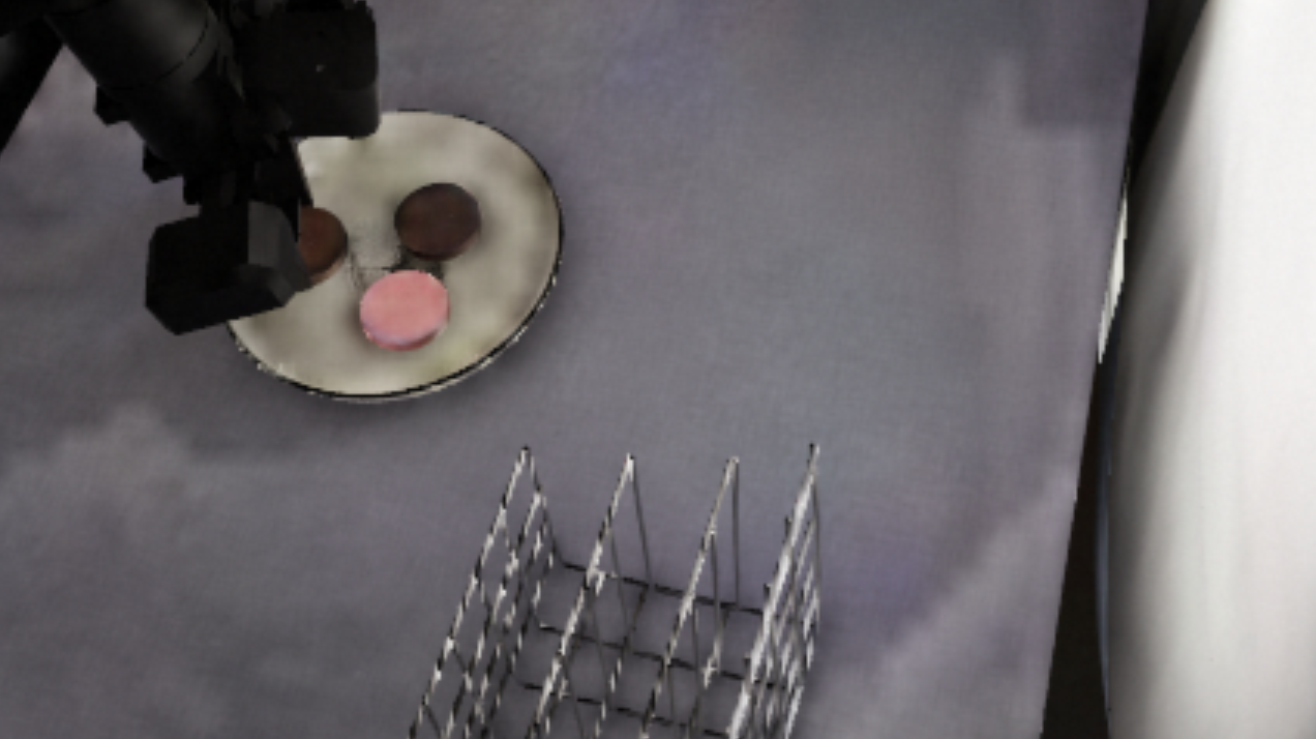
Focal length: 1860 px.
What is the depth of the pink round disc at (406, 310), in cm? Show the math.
Actual size ≈ 4.4 cm
Endpoints: (360, 310), (449, 310)
Size in pixels = 449 - 360 = 89 px
Depth = focal length · actual size / size in pixels = 1860 · 4.4 / 89 = 92.0 cm
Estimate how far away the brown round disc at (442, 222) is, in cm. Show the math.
Actual size ≈ 4.7 cm
Endpoints: (394, 222), (484, 222)
Size in pixels = 484 - 394 = 90 px
Depth = focal length · actual size / size in pixels = 1860 · 4.7 / 90 = 97.1 cm
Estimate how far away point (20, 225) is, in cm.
100.0
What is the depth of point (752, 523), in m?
0.847
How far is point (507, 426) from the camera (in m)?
0.892
